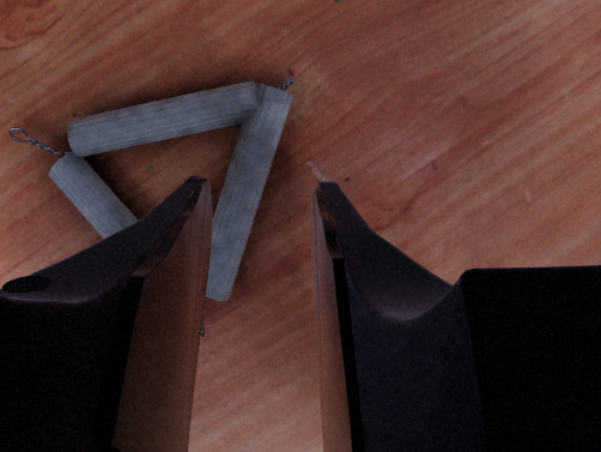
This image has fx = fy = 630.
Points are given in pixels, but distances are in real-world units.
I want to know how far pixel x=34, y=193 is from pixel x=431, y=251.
Approximately 121 mm
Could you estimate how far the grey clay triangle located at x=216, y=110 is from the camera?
Approximately 167 mm
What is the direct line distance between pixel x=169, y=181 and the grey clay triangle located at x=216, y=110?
Approximately 28 mm
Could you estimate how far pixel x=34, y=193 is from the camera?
Approximately 181 mm
